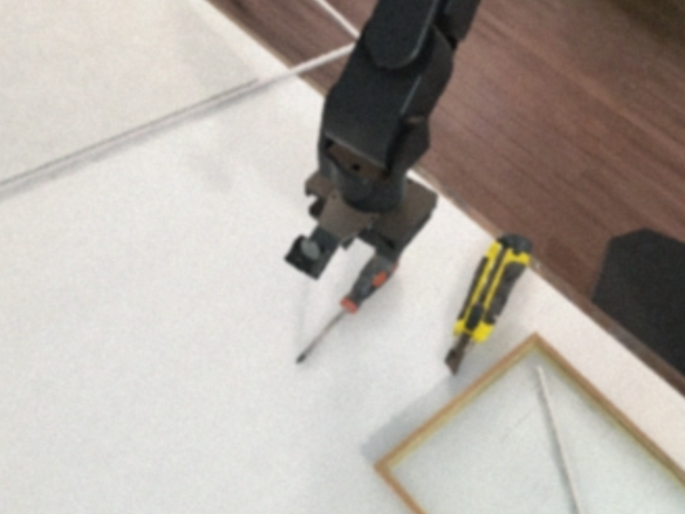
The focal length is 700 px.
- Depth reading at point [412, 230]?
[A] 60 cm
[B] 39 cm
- [A] 60 cm
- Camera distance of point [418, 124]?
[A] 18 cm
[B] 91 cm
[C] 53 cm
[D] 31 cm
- [C] 53 cm
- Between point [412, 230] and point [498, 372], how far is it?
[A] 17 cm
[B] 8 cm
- [A] 17 cm
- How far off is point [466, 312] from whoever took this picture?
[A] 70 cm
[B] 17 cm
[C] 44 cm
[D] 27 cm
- [A] 70 cm
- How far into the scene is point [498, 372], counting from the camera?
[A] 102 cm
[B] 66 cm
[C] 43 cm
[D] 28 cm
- [B] 66 cm
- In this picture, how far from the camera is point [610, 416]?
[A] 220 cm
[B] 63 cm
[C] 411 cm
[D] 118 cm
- [B] 63 cm
